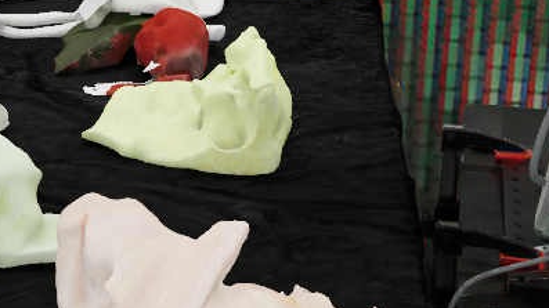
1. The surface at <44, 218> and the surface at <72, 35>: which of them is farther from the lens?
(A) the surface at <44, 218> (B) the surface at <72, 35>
(B)
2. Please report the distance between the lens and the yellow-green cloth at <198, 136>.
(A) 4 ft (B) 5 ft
(A)
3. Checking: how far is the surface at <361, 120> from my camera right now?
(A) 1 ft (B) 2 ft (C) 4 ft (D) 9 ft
(C)
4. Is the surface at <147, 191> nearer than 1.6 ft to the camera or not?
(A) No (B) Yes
(A)
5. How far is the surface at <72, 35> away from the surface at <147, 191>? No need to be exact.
1 ft
